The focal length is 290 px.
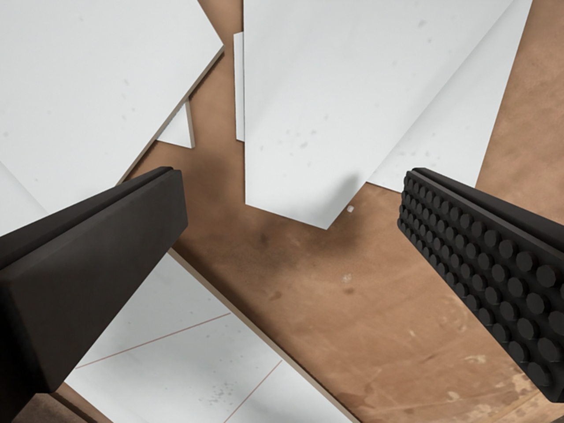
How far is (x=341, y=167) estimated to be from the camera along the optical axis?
137 mm

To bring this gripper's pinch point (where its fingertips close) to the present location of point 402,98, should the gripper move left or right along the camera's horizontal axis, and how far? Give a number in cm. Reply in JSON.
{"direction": "right", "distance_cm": 4.9}

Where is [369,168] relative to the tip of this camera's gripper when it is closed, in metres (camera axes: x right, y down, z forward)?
(0.038, -0.012, 0.029)

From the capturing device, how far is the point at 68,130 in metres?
0.13

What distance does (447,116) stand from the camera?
0.13 m

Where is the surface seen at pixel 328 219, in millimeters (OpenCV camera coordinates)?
(24, 4, 148)

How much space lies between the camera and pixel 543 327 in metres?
0.04

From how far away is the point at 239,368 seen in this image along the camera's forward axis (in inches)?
7.40

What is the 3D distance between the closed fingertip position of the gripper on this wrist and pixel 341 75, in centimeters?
5.6

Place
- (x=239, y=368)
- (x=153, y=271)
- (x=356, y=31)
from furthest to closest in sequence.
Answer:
(x=239, y=368)
(x=153, y=271)
(x=356, y=31)

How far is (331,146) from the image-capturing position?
13.4 cm

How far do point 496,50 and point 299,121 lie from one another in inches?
3.43

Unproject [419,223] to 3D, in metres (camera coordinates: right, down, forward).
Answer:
(0.039, 0.003, 0.081)

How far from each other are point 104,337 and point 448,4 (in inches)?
9.91

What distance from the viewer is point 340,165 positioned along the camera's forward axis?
0.14m

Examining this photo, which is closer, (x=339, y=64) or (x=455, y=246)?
(x=455, y=246)

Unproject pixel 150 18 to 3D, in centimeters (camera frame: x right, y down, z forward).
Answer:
(-5.4, -8.0, 11.8)

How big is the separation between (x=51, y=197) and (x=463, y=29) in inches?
7.90

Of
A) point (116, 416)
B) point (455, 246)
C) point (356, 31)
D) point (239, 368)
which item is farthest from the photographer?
point (116, 416)

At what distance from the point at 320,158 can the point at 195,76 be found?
6.7 cm

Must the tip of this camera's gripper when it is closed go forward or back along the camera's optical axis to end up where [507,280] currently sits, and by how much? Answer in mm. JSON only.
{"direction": "back", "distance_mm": 58}

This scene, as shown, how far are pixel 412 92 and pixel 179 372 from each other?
0.21 m

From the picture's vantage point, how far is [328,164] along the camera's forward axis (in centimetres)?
13.7

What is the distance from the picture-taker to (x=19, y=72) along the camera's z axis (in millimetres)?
125

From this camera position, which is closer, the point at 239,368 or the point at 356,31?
the point at 356,31

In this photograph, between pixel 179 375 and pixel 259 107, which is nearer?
pixel 259 107

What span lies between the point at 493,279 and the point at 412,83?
9.7 cm
